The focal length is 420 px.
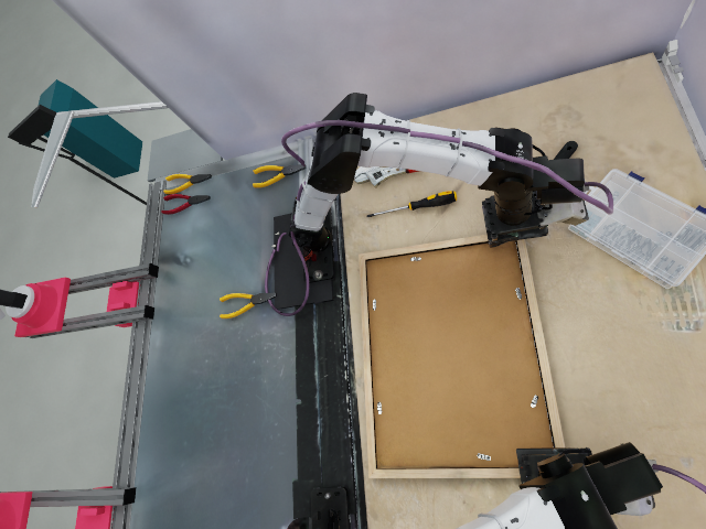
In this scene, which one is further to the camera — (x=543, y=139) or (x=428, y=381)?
(x=543, y=139)

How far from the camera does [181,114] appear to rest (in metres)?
0.98

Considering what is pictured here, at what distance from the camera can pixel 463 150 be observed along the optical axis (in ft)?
1.84

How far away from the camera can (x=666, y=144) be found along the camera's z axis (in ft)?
2.67

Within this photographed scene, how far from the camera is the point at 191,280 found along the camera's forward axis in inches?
41.80

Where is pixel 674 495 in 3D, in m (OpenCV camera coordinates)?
(0.490, 0.352, 0.647)

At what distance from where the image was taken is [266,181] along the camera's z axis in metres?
1.07

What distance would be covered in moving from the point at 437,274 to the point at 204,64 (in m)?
0.63

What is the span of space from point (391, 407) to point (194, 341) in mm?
496

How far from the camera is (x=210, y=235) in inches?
42.91

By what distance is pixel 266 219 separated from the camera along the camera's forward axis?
105.1 cm

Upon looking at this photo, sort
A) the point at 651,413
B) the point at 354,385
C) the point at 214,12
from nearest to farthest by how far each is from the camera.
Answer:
the point at 651,413 → the point at 214,12 → the point at 354,385

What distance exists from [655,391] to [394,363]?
1.430 ft

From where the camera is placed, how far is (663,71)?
0.89 m

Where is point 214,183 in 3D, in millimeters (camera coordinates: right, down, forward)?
(-372, -218, 1143)

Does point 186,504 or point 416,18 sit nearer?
point 416,18

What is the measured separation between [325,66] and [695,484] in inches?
35.39
